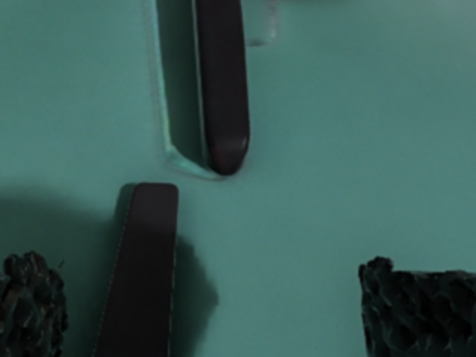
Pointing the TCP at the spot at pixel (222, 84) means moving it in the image up.
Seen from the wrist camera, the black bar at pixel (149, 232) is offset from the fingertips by 1.5 cm left.
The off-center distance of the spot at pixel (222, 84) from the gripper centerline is 0.8 cm right.
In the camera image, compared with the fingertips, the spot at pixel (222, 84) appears higher.
